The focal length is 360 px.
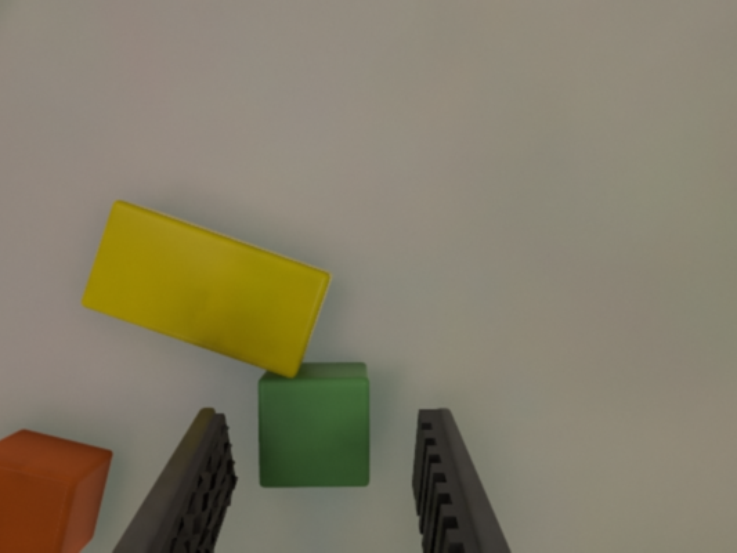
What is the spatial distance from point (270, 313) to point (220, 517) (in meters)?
0.045

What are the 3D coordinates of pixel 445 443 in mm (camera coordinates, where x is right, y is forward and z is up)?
(15, 73, -33)

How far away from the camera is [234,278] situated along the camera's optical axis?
8.9 centimetres

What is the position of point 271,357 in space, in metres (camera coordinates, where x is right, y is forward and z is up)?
(-0.025, 0.090, -0.020)

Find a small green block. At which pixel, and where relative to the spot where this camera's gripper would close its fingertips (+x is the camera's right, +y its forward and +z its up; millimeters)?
(315,436), offset (-4, 6, 0)

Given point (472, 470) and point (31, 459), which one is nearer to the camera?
point (472, 470)

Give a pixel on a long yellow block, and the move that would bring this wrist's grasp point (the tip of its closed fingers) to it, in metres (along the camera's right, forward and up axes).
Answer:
(212, 295), offset (-0.029, 0.003, 0.036)

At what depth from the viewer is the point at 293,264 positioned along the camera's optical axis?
9.0 centimetres

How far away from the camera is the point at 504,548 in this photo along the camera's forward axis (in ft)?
0.182

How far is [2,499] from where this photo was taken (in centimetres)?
8.9

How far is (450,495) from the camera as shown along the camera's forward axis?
0.063 meters

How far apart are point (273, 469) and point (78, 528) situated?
0.060 meters

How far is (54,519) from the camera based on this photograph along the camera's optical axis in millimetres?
89

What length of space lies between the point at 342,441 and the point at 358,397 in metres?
0.012

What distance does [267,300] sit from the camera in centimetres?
9.0

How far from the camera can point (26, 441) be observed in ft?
0.323

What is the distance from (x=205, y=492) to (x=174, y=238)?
0.058 meters

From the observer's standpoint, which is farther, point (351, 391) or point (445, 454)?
point (351, 391)
